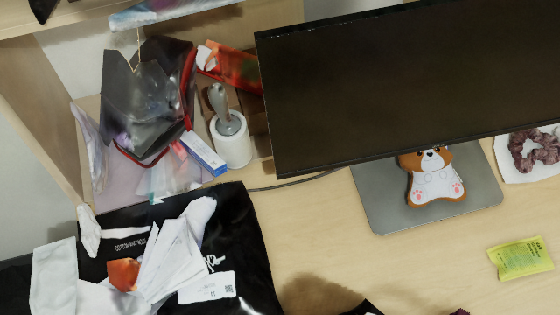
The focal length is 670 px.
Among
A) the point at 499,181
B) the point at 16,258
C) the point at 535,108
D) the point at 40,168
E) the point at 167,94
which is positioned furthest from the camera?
the point at 16,258

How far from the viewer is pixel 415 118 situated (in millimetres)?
989

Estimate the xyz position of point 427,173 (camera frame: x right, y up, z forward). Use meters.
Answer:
(0.258, -0.028, 1.166)

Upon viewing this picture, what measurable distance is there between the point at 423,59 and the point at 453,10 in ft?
0.30

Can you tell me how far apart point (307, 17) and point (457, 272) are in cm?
57.0

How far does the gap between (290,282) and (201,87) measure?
40.1 centimetres

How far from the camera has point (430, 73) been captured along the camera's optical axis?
89.4 centimetres

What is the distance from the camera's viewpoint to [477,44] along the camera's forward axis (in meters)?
0.86

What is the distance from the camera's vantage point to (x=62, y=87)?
1296mm

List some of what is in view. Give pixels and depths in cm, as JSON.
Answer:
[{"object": "white lint roller", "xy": [226, 139], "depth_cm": 115.3}, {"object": "purple scrunchie", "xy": [535, 155], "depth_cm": 121.7}, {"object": "white papers", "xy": [172, 259], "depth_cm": 109.1}]

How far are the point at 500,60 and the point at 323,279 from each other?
482mm

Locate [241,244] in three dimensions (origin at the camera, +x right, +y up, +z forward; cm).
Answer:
(-6.6, -15.2, 116.0)

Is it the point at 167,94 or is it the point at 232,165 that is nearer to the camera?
the point at 167,94

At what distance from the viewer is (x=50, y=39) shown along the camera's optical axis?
3.951 feet

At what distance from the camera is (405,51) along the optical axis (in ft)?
2.76

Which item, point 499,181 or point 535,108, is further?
point 499,181

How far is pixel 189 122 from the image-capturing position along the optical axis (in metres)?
1.16

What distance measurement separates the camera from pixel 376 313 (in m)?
1.08
